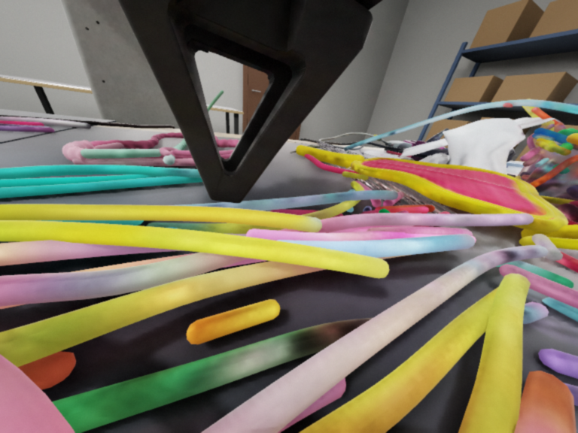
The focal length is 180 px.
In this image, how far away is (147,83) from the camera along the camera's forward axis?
38.9cm

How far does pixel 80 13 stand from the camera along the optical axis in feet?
1.015

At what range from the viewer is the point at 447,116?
312 mm

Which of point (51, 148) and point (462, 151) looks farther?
point (462, 151)

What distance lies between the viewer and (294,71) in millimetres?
64

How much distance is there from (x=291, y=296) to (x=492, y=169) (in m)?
0.340

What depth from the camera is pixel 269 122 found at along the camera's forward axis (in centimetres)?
6.7

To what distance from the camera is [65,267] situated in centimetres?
6.3

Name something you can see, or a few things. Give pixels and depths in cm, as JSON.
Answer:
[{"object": "yellow strand", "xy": [141, 233], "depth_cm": 5.2}, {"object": "pink fan", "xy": [497, 189], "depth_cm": 15.2}]

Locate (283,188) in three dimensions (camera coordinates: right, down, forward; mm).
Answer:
(-5, -24, 156)

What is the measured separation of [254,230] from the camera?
6.1cm

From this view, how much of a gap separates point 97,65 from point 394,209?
56.9 cm

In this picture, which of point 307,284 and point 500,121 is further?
point 500,121

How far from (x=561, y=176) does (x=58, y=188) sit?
0.462m

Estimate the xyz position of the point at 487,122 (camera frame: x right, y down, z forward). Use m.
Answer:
(0.306, -0.145, 0.277)

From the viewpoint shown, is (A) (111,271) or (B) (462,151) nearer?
(A) (111,271)

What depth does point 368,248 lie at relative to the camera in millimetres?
61

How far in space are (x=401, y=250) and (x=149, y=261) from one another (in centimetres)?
8.3
